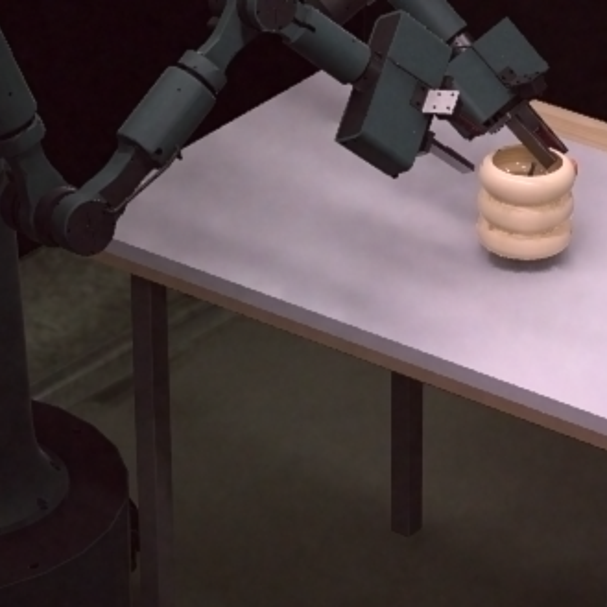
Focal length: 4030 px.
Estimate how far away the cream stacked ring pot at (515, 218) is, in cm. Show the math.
Real size: about 10.4 cm
Edge pixels: (478, 198), (573, 206)
Apparent size = sqrt((573 - 478)^2 + (206 - 198)^2) = 95 px
Depth = focal length * real size / apparent size = 4030 * 10.4 / 95 = 441.2 cm
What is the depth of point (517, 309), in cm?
430.5
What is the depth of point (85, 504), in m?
4.66
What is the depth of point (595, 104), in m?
5.86
